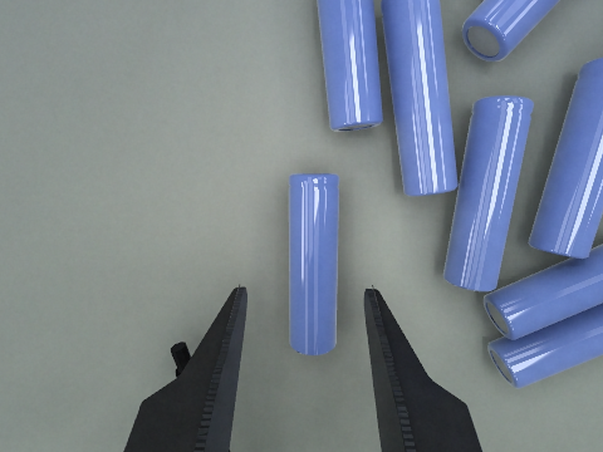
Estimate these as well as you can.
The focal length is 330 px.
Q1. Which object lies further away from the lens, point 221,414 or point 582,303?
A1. point 582,303

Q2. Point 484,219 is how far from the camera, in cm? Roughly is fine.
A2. 11

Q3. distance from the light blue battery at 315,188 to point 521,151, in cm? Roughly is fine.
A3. 7

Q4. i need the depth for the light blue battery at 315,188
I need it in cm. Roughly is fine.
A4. 11

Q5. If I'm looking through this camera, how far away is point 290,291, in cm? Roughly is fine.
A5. 12

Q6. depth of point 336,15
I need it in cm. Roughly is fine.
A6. 10

